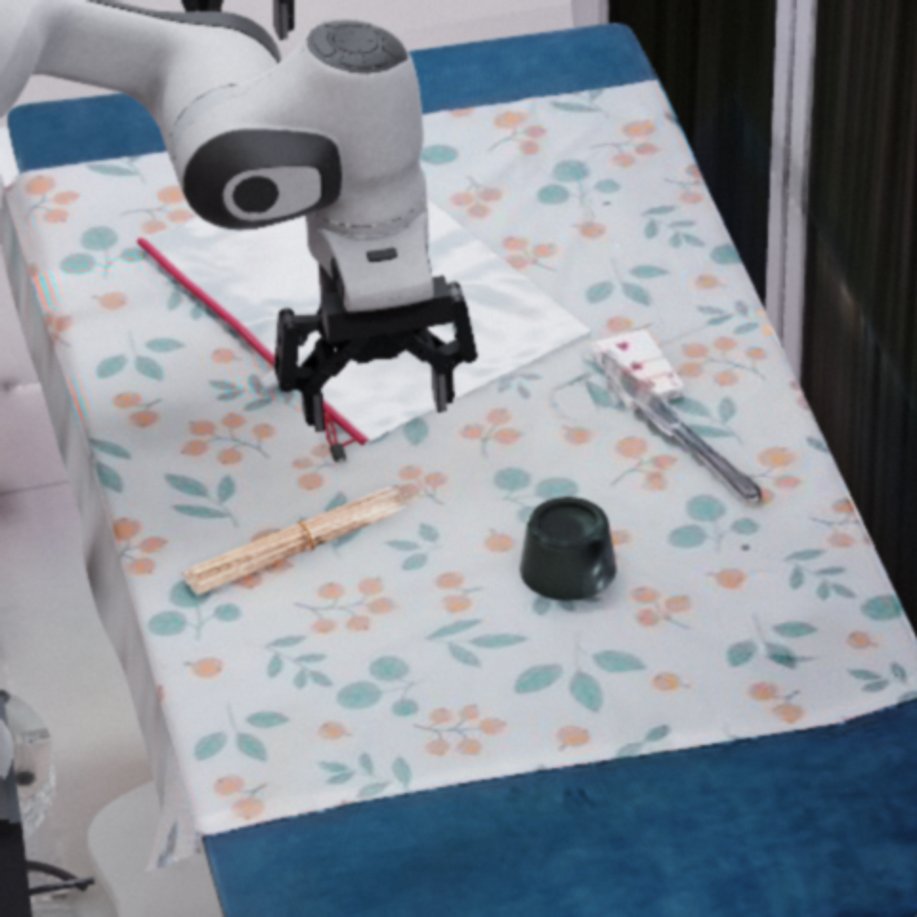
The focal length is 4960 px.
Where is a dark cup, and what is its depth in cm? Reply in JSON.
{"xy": [562, 553], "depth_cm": 390.6}
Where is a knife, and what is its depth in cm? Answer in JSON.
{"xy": [749, 490], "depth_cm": 401.6}
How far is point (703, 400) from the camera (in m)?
4.12
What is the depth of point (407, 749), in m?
3.80
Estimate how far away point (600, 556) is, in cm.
392.2
